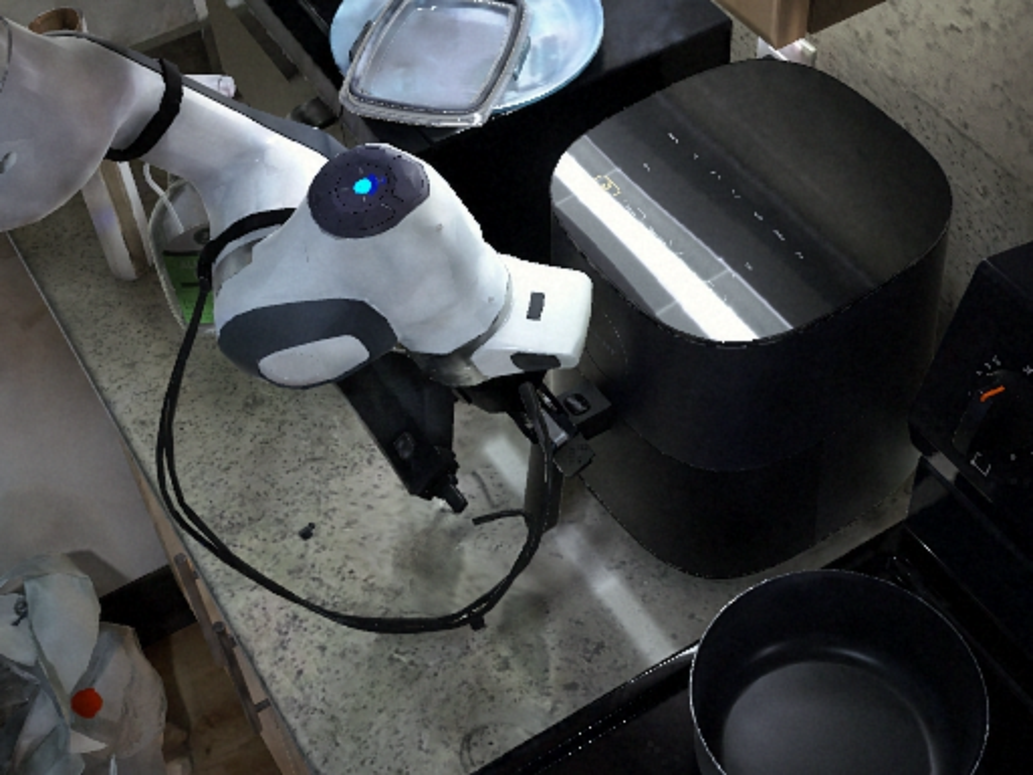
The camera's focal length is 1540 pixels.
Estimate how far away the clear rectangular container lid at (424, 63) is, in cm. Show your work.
Actual size ≈ 13.6 cm
Edge pixels: (351, 63), (524, 63)
Size in pixels = 524 − 351 = 173 px
Depth = focal length × actual size ÷ size in pixels = 1540 × 13.6 ÷ 173 = 121.1 cm
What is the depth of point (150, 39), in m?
1.586
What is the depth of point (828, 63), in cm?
125.0
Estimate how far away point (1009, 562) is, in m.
1.085
